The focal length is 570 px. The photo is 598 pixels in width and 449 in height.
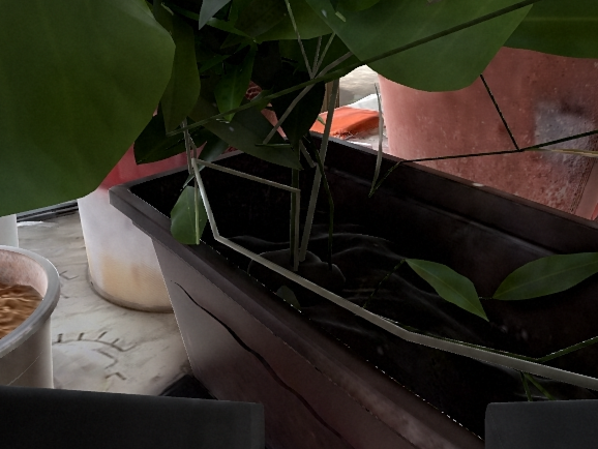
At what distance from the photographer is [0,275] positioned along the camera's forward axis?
301mm

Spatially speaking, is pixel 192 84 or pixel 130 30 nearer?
pixel 130 30

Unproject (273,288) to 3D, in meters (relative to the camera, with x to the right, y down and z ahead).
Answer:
(-0.013, 0.033, 0.302)

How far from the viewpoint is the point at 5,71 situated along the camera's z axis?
11.4cm

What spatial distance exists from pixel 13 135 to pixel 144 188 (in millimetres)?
212

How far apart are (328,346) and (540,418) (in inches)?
5.27

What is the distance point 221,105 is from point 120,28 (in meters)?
0.085

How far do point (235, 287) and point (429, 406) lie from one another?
0.298ft

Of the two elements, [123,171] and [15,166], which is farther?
[123,171]

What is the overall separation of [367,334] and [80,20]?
0.190 meters

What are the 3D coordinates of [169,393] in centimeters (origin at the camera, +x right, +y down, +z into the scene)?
(-7.7, 10.0, 34.8)

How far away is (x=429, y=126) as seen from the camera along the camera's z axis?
44.7cm

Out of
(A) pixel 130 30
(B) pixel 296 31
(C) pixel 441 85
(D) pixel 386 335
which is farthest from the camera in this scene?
(D) pixel 386 335

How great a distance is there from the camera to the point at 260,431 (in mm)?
74

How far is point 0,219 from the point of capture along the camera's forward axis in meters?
0.392

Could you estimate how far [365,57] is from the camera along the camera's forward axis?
195mm

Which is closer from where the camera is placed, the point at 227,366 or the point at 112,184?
the point at 227,366

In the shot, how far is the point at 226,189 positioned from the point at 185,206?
10.0 centimetres

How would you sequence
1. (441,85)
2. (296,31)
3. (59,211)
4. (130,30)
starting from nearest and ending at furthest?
(130,30)
(441,85)
(296,31)
(59,211)

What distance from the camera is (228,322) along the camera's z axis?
0.282 meters

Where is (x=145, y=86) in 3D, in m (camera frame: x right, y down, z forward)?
(-0.039, -0.035, 0.145)

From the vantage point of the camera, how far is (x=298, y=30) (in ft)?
0.766

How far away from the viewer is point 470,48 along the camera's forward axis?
5.93 inches
